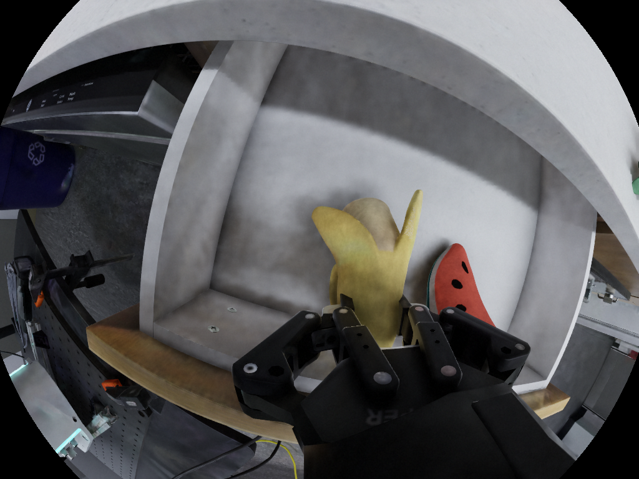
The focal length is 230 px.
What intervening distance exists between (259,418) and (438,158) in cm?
25.5

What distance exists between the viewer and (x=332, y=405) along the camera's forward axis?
2.45 inches

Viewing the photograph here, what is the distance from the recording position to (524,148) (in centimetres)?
21.0

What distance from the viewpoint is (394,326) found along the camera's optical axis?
13.4 cm

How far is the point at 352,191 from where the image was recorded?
0.210 meters

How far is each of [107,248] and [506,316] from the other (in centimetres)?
156.0

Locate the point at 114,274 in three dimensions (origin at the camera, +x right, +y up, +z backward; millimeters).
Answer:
(-1115, -188, -916)

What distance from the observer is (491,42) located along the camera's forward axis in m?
0.048

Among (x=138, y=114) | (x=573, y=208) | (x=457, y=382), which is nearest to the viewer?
(x=457, y=382)

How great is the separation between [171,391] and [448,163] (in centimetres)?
29.7

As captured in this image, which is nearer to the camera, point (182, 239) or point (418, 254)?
point (182, 239)

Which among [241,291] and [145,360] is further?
[241,291]

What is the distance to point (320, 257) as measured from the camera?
213 mm

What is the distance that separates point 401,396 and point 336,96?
9.54 inches

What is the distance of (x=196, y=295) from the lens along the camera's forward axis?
0.610 feet

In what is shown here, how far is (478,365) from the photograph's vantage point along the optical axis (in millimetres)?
91

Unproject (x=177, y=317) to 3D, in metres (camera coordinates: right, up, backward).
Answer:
(-0.101, -0.056, -0.139)

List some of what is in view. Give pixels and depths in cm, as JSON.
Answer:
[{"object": "yellow banana", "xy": [351, 240], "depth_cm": 14.7}]
